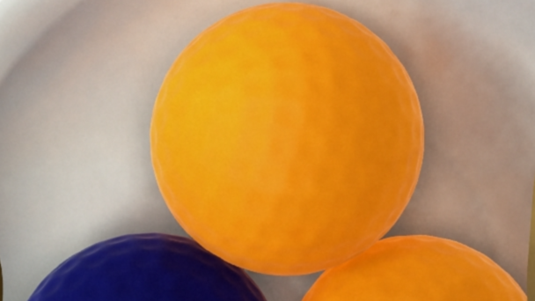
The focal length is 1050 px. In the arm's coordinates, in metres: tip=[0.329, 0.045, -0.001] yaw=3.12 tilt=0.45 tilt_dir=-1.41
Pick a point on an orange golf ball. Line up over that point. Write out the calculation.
Orange golf ball: pixel (290, 135)
Spot straight below the gripper: (326, 153)
Gap right in the picture ≈ -0.005 m
Gap up in the picture ≈ 0.003 m
Picture right, in the arm's axes = (cos(yaw), sin(yaw)) = (cos(3.12), sin(3.12)) = (-1.000, 0.022)
Picture up, in the arm's axes = (-sin(yaw), cos(yaw)) = (-0.022, -1.000)
Move = gap right × picture right + gap up × picture up = -0.005 × (-1.000, 0.022) + 0.003 × (-0.022, -1.000) = (0.005, -0.003) m
Target = tip + move = (0.329, 0.045) + (0.005, -0.003) = (0.334, 0.042) m
Length of the move = √(0.005² + (-0.003)²) = 0.006 m
Already lined up (within 0.02 m)? 0.006 < 0.02, so yes
